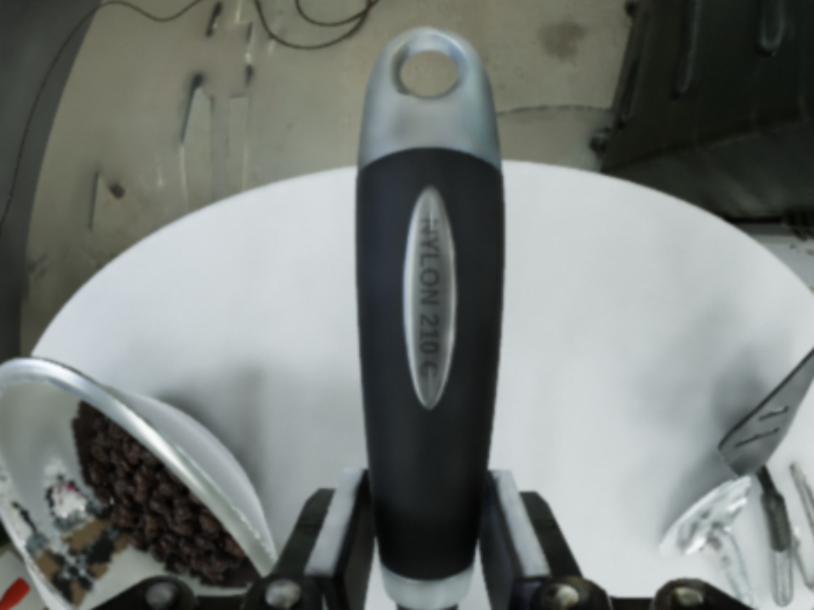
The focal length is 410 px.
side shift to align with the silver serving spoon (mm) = 170 right
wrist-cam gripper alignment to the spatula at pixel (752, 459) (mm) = 192 right, then 62 down
